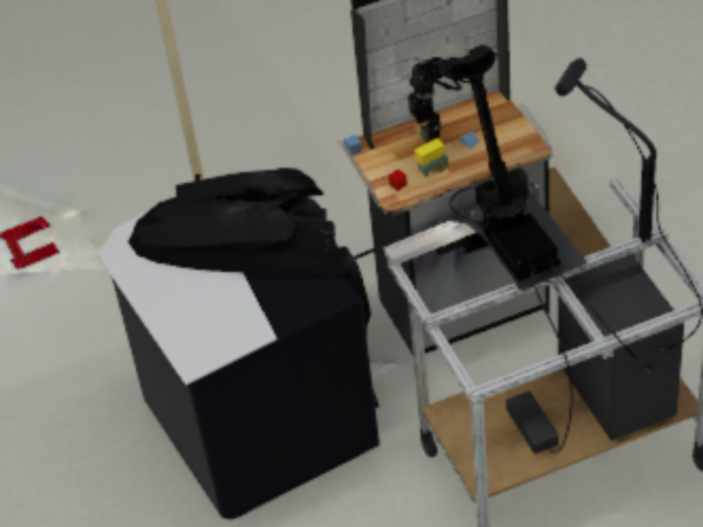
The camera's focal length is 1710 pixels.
dist the black jacket seen at (243, 224) to the box seen at (266, 360) (cm): 33
depth reading for the spot at (544, 417) (cm): 364
estimated 3D distance, the spot at (317, 247) to the spot at (423, 62) (cm): 45
measured depth of the spot at (317, 247) (cm): 360
